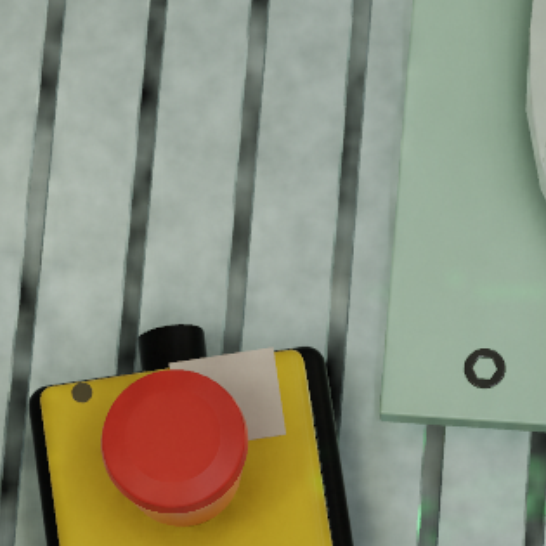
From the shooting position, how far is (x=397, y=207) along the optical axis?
4.511ft

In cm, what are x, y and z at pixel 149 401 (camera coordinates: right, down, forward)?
(-3.4, 3.5, 126.9)

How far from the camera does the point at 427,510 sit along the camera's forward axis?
4.456 feet

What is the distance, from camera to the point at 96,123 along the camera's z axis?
1.397m

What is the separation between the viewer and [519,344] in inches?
53.55

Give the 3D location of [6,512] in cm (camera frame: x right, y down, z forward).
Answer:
(-7.9, 7.1, 136.5)

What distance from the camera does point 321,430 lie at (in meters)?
1.342

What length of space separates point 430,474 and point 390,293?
2.15 inches

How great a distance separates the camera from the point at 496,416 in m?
1.354

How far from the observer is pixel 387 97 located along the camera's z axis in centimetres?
139.5

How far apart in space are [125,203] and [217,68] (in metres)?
0.051

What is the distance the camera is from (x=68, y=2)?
1410 mm
